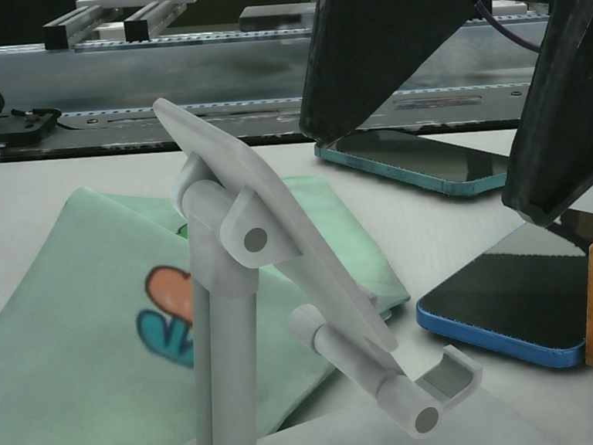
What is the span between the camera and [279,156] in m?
0.656

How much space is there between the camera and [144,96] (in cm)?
87.7

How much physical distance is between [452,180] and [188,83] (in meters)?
0.451

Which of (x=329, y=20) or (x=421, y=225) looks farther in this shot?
(x=421, y=225)

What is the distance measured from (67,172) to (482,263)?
1.138 ft

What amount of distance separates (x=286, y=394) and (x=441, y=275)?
13.8 centimetres

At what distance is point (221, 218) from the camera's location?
8.47 inches

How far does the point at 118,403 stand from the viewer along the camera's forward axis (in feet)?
1.001

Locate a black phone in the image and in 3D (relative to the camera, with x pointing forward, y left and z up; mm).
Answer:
(391, 159), at (585, -60, 40)

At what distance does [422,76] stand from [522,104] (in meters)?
0.155

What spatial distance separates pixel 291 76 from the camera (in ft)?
3.011

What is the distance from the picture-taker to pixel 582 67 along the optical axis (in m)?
0.207

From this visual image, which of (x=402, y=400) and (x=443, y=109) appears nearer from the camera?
(x=402, y=400)

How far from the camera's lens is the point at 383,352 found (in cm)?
24.4

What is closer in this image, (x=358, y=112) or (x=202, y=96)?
(x=358, y=112)

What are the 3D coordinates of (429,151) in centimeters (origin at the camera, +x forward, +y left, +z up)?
(60.3, -8.7, 4.7)

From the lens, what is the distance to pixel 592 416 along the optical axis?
0.315 m

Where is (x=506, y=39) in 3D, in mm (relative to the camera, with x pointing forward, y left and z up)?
(1037, -237, 207)
